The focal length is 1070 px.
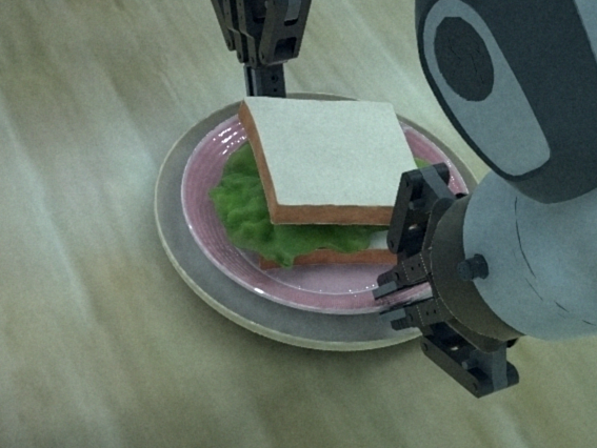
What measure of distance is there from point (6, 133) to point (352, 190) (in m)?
0.256

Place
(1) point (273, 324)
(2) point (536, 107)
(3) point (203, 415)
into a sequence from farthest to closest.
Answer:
(1) point (273, 324), (3) point (203, 415), (2) point (536, 107)

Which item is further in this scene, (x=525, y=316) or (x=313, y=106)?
(x=313, y=106)

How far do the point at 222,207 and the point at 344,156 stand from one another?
0.084 m

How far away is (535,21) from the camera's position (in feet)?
1.152

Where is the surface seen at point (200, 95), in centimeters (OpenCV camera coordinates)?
(-7.3, -9.6, 79.3)

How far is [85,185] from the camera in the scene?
0.716 m

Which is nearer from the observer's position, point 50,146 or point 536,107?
point 536,107

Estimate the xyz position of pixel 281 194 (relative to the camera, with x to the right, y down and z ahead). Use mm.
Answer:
(-10, -18, 632)

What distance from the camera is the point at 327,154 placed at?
67.2 centimetres

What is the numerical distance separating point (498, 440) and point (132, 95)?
1.191 feet

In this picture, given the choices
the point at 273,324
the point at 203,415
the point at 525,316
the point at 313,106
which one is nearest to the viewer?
the point at 525,316

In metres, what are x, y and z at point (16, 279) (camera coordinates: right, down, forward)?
(-0.174, 0.034, 0.656)

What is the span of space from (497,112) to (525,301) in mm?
103

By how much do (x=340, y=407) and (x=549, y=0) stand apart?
1.098ft

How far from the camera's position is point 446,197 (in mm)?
560

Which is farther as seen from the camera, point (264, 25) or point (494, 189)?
point (264, 25)

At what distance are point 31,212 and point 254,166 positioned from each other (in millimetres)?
149

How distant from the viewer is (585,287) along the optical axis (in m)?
0.416

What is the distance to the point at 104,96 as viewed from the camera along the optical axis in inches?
30.65

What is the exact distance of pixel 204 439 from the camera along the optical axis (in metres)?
0.599

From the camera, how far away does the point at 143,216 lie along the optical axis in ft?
2.313

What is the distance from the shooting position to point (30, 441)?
0.583 metres
